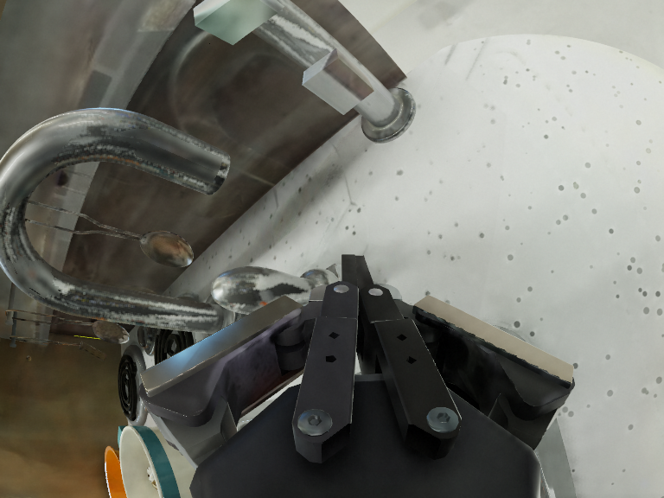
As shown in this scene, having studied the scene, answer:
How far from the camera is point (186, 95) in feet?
0.589

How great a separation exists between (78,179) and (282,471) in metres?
0.220

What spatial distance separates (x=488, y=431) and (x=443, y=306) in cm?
4.8

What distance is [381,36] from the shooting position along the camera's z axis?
41.18 inches

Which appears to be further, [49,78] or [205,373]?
[49,78]

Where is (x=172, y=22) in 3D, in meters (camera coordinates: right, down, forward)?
(-0.075, -0.107, 0.117)

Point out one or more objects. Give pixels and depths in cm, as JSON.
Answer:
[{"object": "hanging utensil", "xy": [175, 253], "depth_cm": 21.9}, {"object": "faucet", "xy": [16, 177], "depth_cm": 6.1}]

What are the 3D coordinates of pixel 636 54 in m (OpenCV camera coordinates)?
(0.767, -0.491, 0.468)

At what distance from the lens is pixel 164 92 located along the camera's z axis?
0.171 metres

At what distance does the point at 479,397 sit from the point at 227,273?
10.0 cm

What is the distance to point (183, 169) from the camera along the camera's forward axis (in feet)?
0.293

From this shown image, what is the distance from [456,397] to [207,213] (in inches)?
10.55

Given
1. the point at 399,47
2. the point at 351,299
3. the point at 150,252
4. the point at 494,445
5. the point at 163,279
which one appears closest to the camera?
the point at 494,445

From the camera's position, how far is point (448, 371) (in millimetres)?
103

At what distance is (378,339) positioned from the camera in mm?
83

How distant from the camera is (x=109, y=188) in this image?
0.222 meters

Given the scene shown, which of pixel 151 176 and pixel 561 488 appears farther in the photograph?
pixel 151 176

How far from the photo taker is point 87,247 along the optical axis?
0.895ft
